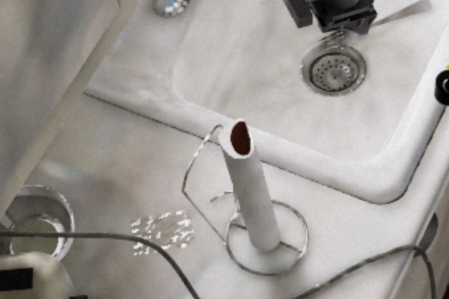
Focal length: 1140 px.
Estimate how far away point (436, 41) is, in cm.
197.8
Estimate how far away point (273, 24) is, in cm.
205.5
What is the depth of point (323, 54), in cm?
204.0
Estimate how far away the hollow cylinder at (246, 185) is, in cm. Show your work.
True size ≈ 4.3 cm
Edge pixels: (234, 190), (266, 180)
Size in the image = √((266 - 234)² + (190 - 180)²) = 34 px
Depth = focal length × true size / size in the image = 1140 × 4.3 / 34 = 144.2 cm
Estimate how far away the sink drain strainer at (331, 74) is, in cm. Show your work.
True size ≈ 7.4 cm
Edge pixels: (319, 87), (348, 58)
Size in the image = √((348 - 319)² + (87 - 58)²) = 41 px
Depth = focal length × true size / size in the image = 1140 × 7.4 / 41 = 205.8 cm
